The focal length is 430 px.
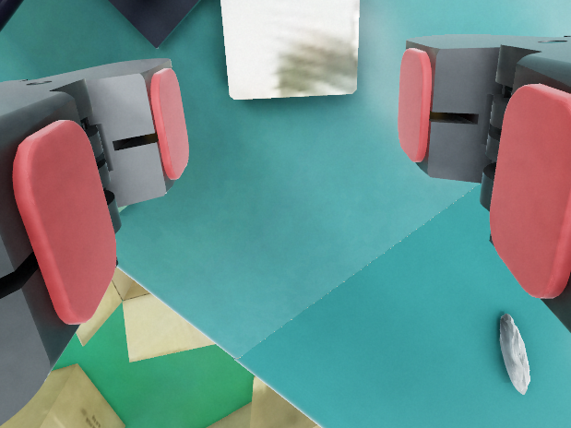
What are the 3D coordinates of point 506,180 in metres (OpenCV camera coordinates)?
(0.042, -0.006, 0.083)

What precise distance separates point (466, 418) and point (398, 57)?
26.7 centimetres

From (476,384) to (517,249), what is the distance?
272 millimetres

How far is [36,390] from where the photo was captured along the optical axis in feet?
0.217

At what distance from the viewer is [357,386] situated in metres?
0.311

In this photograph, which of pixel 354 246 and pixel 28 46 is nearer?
pixel 28 46

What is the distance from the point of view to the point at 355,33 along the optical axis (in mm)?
186

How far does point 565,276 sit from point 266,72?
0.507 feet

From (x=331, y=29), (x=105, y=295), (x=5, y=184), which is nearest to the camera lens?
(x=5, y=184)

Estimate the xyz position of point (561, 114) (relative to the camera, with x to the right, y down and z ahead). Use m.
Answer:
(0.040, -0.015, 0.064)

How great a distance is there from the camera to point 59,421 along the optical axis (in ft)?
3.892

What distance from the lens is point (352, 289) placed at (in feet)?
0.895

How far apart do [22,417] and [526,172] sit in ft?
4.823

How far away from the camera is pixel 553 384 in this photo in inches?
12.18

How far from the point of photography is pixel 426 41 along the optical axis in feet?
0.452

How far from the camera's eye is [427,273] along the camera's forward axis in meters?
0.268

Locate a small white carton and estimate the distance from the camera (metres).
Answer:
(273,38), 0.187 metres

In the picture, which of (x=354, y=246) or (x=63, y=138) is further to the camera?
(x=354, y=246)
